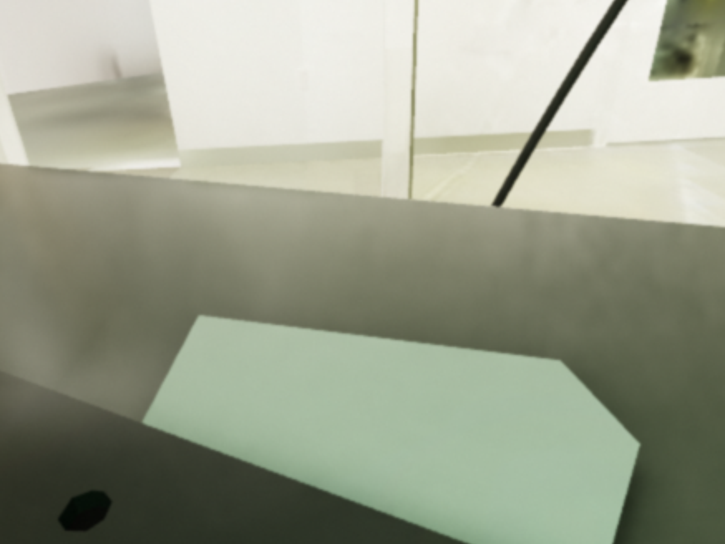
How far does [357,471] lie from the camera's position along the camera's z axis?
0.221ft

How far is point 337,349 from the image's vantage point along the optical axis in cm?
9.2

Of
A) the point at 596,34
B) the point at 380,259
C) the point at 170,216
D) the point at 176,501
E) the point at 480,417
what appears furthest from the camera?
the point at 596,34

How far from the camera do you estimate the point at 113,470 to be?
0.056 metres

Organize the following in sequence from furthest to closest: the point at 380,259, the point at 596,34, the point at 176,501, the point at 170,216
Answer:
the point at 596,34, the point at 170,216, the point at 380,259, the point at 176,501

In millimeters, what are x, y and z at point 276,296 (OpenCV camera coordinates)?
(-20, 6, 122)

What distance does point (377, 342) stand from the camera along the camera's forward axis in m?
0.094

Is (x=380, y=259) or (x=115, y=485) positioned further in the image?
(x=380, y=259)

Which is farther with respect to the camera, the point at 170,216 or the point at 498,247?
the point at 170,216

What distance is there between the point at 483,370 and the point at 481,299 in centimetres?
3.4

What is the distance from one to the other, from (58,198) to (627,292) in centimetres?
18.8

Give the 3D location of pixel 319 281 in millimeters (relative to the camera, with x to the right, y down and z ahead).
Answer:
(-11, 2, 128)

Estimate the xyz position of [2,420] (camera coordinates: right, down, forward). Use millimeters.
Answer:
(-46, 19, 63)

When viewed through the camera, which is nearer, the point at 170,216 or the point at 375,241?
the point at 375,241

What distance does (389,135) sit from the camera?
57.99 inches

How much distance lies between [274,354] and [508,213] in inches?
3.90

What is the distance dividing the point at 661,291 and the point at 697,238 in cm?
3.5

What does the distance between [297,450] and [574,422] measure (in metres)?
0.038

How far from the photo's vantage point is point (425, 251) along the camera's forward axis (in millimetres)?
142

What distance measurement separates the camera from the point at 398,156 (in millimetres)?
1500

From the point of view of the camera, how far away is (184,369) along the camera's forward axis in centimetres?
8.7

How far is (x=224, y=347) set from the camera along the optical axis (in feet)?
0.305

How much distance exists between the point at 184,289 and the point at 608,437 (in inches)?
3.65
